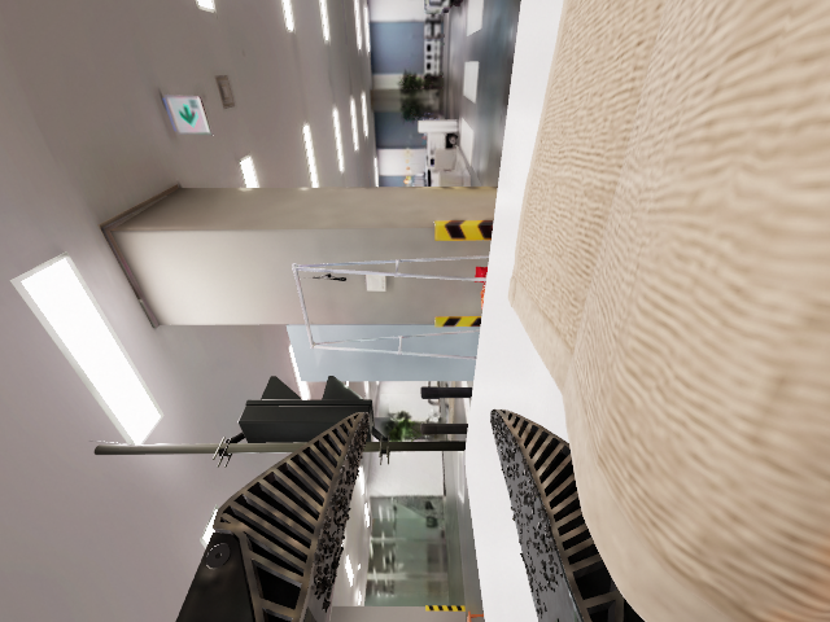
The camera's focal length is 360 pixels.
| pixel (598, 235) left or right of hand | right |
| pixel (527, 594) sideways distance from gripper | 0.094 metres right |
| left or right from the jaws to pixel (555, 52) | right |
